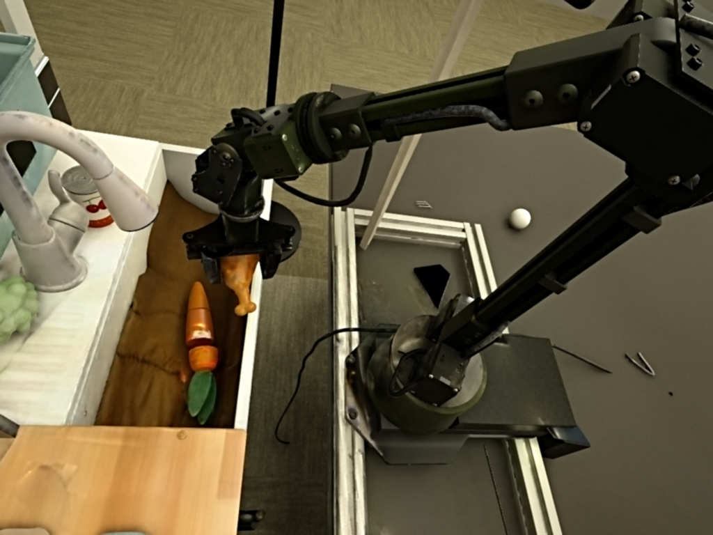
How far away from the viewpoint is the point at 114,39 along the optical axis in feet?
5.157

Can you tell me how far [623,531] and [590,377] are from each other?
0.180 meters

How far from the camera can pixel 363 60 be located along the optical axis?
6.196 feet

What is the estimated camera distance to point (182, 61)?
1592 mm

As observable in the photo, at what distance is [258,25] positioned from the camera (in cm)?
185.0

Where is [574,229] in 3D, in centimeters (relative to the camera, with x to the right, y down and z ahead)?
(12.9, -2.3, 25.5)

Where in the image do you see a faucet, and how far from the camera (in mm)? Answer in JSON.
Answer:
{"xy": [136, 205], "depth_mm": 358}

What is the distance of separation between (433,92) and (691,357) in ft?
2.183

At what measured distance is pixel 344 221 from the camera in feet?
1.995

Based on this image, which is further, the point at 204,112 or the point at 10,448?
the point at 204,112

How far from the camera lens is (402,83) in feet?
6.110

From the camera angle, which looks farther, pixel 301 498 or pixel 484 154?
pixel 301 498

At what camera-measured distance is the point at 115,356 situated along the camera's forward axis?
49.1 cm

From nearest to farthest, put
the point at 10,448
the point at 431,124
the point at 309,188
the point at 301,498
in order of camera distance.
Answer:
the point at 431,124 → the point at 10,448 → the point at 301,498 → the point at 309,188

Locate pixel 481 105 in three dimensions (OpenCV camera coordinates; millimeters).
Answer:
(64, -82, 218)

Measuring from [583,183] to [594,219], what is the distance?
2.239ft

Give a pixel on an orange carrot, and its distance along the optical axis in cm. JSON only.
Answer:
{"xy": [198, 389], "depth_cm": 52.1}

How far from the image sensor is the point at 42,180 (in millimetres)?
514

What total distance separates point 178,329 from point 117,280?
130mm
